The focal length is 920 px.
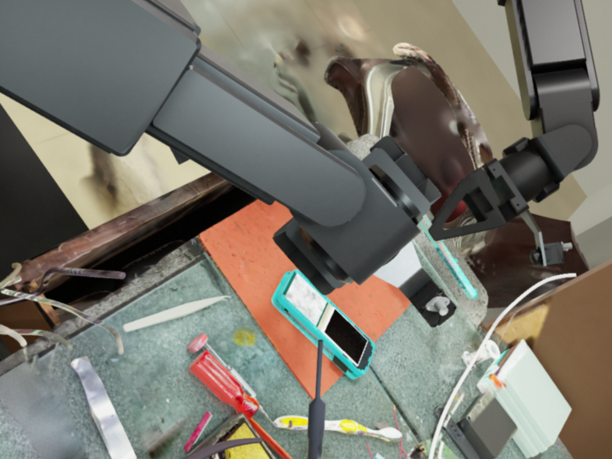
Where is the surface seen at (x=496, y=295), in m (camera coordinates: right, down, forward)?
(0.377, 0.130, 1.812)

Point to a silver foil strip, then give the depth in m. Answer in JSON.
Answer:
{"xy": [102, 419], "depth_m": 0.730}

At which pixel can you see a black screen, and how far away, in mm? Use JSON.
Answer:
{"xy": [339, 324], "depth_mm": 951}

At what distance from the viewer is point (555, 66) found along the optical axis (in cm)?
101.3

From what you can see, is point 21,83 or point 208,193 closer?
point 21,83

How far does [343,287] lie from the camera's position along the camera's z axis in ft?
3.331

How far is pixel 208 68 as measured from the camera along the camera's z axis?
0.532m

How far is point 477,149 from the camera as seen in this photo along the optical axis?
1606 mm

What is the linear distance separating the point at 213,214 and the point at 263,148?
1.999ft

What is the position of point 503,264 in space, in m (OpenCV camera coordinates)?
(0.356, 0.062, 1.648)

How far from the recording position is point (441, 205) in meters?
1.924

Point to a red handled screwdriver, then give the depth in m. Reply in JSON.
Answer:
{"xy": [218, 377], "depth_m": 0.808}

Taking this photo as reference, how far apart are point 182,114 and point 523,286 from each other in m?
1.328

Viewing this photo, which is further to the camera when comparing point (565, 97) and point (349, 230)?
point (565, 97)

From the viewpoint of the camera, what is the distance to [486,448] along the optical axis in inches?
40.44

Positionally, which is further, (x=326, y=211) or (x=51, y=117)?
(x=326, y=211)

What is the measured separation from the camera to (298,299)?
93.1 centimetres

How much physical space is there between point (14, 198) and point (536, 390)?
32.87 inches

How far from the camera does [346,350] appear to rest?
93.9 cm

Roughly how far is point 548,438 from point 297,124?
0.673m
